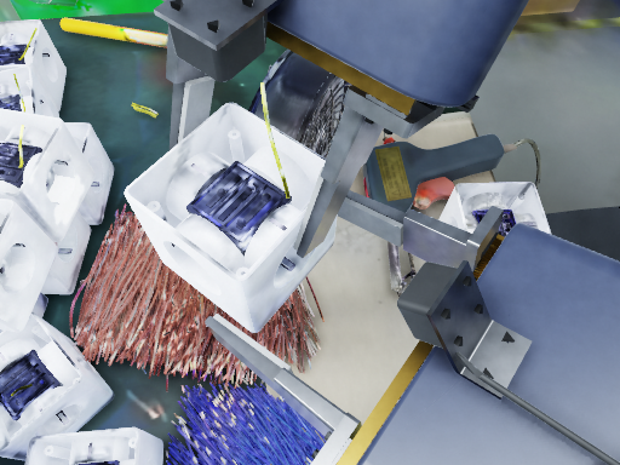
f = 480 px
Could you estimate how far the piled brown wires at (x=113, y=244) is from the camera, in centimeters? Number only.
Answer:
46.3
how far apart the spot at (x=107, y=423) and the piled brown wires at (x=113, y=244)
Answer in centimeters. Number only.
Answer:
16.1
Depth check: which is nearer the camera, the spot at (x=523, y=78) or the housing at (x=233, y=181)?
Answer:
housing at (x=233, y=181)
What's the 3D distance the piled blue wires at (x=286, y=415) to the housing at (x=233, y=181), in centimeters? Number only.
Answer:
24.7
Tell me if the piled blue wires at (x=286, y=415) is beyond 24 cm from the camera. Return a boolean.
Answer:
True
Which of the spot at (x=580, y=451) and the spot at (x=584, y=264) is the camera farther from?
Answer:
spot at (x=584, y=264)
